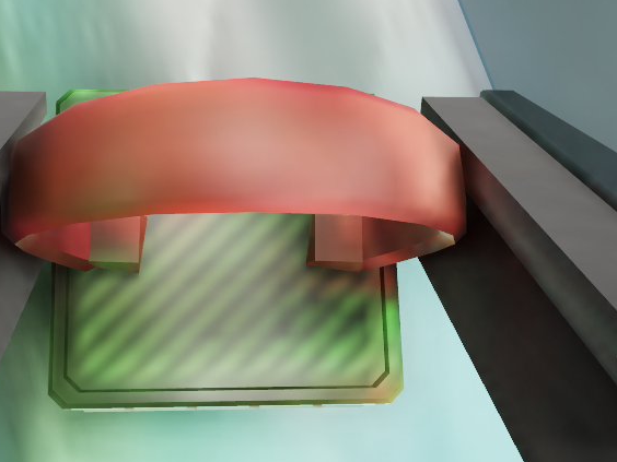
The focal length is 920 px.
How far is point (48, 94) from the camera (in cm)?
14.8
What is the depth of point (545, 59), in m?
0.156
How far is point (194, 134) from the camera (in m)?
0.079
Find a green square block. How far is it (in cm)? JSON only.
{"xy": [262, 268], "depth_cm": 11.7}
